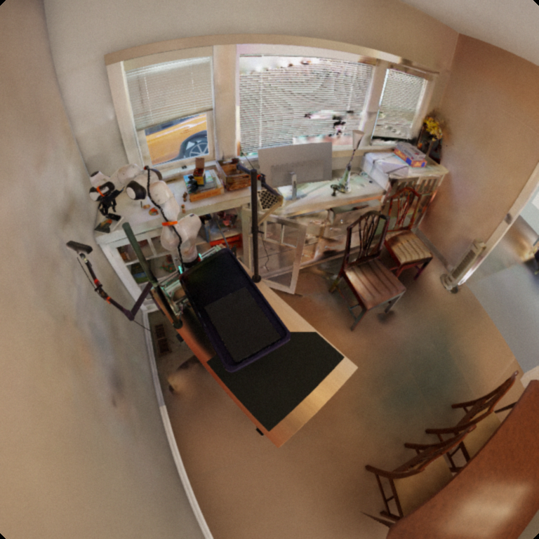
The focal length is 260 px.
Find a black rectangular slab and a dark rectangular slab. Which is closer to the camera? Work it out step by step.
Black rectangular slab: pixel (221, 271), depth ≈ 137.3 cm
Dark rectangular slab: pixel (235, 321), depth ≈ 117.6 cm
Compare the depths: 117.6 < 137.3
Closer: dark rectangular slab
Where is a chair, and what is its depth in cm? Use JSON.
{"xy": [353, 269], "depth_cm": 222.7}
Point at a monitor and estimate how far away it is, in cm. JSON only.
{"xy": [285, 175], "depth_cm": 203.4}
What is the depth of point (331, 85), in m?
1.729
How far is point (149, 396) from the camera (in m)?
1.659
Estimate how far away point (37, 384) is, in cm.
56.2
